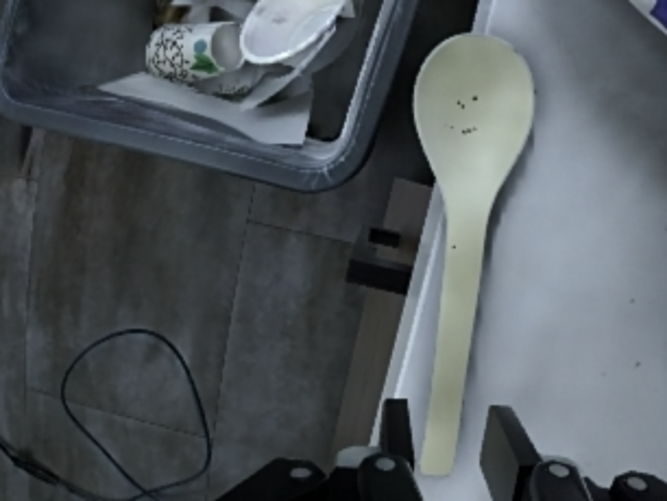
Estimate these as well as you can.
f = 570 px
Identify whichever of the spot at (382, 79) and the paper sheet at (286, 114) lies farther from the camera.
Answer:
the paper sheet at (286, 114)
Identify whichever of the spot at (77, 282) and the spot at (129, 40) lies farther from the camera.
Answer:
the spot at (77, 282)
What depth does the camera see the spot at (140, 417) at?
Answer:
1141 millimetres
Can you estimate how far the paper sheet at (286, 114) is from the spot at (77, 282)?
Answer:
714 millimetres
Give the depth of the spot at (240, 186) relative to the camera.
Answer:
1055 millimetres
